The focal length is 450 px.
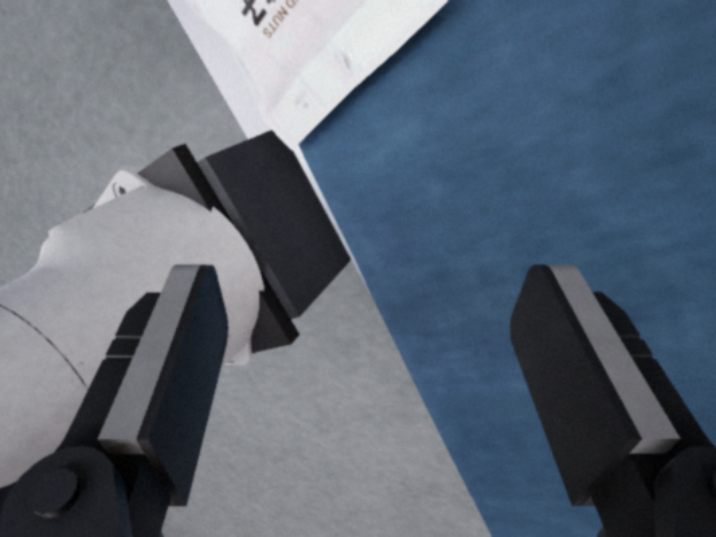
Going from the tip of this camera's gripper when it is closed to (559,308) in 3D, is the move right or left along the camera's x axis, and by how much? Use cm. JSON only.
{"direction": "right", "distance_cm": 3.2}

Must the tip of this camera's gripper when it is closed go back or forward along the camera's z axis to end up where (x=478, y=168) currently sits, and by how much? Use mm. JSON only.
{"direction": "forward", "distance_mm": 154}

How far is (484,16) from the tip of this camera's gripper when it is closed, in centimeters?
18.2

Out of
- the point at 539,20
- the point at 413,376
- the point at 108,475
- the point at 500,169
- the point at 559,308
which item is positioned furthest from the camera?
the point at 413,376

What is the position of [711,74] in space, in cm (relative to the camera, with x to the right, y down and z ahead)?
(14.5, -8.0, 19.2)

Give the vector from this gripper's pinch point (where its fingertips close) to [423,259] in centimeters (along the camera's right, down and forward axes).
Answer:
(3.9, -1.2, 19.4)

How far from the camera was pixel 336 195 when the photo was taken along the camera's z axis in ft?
0.95

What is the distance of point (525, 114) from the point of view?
0.742ft

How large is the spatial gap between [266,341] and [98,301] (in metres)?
0.14

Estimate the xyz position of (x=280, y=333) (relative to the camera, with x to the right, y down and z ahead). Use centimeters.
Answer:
(-6.2, 5.2, 35.6)

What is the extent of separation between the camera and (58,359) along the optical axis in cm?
22.6

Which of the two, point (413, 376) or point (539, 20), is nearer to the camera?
point (539, 20)

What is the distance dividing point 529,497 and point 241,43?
0.37 m

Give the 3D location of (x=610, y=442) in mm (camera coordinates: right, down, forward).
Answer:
(35, 24, 64)

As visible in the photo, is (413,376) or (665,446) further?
(413,376)

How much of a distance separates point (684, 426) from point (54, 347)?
0.26m

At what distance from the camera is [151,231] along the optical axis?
0.983 ft

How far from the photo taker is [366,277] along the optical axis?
31.2cm

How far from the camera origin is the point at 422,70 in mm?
235

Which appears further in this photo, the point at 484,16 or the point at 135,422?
the point at 484,16

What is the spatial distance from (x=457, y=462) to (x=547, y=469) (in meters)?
0.07

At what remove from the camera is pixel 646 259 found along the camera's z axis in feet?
0.77

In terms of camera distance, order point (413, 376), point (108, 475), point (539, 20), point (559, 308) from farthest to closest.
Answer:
point (413, 376), point (539, 20), point (559, 308), point (108, 475)

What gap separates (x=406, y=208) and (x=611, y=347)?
210 mm

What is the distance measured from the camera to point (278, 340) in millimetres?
361

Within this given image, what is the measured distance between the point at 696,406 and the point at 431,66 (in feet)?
0.78

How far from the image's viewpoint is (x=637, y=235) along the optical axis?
0.23 m
